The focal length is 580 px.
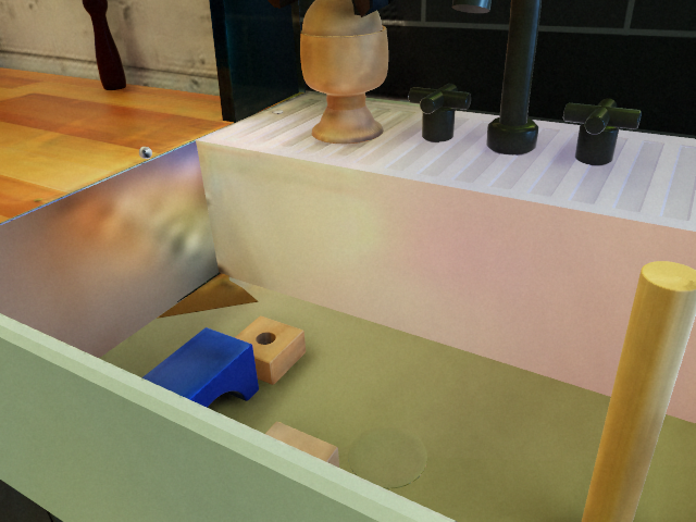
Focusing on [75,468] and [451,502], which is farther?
[451,502]

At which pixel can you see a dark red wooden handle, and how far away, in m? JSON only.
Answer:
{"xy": [107, 75], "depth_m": 0.447}

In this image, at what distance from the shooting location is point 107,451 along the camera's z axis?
185mm

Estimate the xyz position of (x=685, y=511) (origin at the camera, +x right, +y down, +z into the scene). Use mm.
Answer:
(129, 96, 224)

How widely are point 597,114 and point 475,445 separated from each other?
0.160 meters

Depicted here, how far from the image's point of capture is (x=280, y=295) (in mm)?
364

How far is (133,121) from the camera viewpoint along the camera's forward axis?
381 millimetres

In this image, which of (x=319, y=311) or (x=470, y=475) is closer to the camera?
(x=470, y=475)

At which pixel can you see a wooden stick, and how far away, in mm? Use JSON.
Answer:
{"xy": [632, 398], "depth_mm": 166}

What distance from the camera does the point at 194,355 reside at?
10.61 inches

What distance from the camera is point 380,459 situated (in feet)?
0.822

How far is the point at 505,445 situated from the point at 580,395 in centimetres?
5.2

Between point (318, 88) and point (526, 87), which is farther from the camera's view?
point (318, 88)

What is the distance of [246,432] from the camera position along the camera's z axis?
14.5 cm

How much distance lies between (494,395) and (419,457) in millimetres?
54

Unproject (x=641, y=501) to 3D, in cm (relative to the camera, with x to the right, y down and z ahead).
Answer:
(11.4, 9.4, 22.8)

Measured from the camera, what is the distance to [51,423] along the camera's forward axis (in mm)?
199

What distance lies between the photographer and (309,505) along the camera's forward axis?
5.37 inches

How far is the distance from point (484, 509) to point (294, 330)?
0.129 m

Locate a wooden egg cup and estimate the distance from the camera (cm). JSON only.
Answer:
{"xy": [321, 63], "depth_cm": 30.3}
